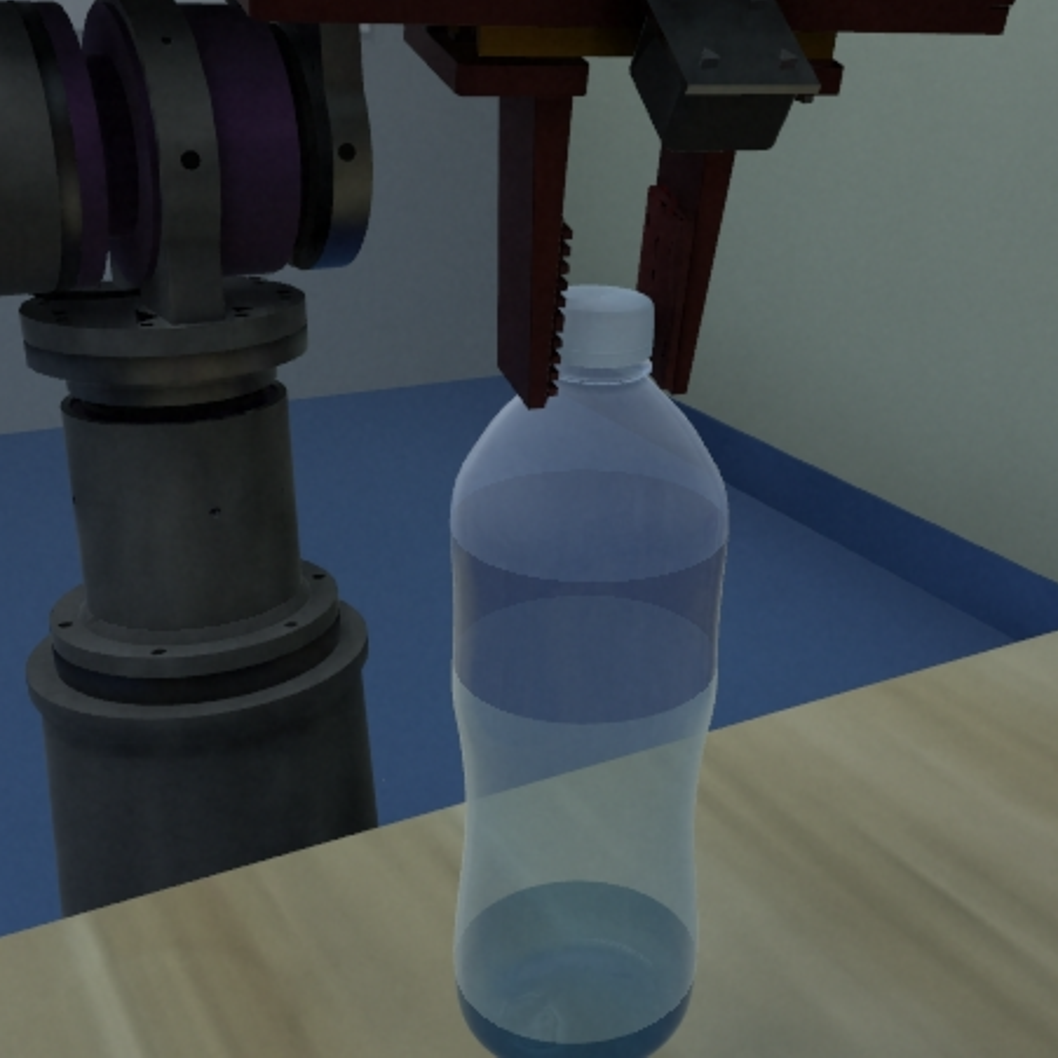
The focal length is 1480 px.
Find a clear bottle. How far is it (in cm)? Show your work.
Position in the image: (613, 665)
Edge pixels: (455, 708), (712, 708)
Size in the image = 712 - 455 = 257 px
Actual size ~ 6.3 cm
Distance from the camera = focal length * actual size / size in the image = 1480 * 6.3 / 257 = 36.3 cm
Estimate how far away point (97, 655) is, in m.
0.674
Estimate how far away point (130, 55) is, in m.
0.606
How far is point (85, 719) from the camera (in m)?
0.670
